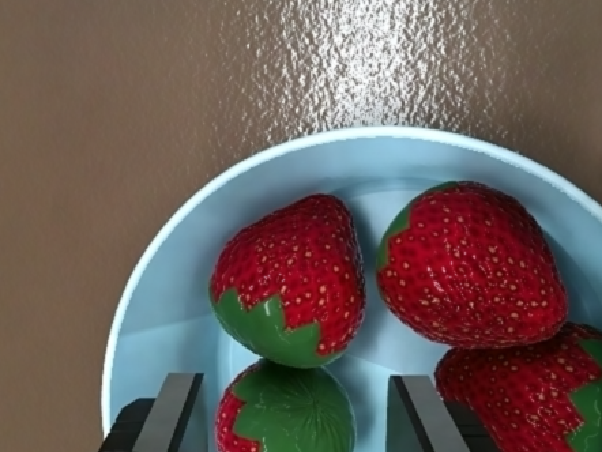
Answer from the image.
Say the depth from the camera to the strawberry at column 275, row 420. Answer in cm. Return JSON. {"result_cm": 17.9}
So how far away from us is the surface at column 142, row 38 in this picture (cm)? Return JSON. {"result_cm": 21.3}
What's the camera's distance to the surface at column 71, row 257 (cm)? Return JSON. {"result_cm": 22.5}
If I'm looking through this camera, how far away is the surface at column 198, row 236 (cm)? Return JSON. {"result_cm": 17.6}
